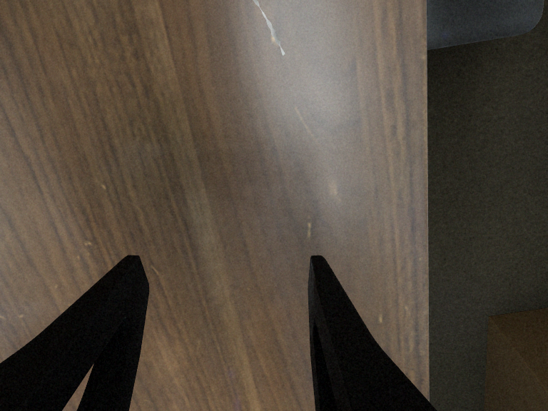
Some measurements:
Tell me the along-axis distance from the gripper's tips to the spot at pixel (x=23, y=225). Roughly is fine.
8 centimeters
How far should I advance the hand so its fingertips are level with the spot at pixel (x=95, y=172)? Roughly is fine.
9 centimeters
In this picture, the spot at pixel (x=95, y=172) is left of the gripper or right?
left
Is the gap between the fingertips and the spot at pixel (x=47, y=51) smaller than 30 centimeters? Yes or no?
yes
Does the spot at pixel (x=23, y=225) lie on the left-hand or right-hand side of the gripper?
left
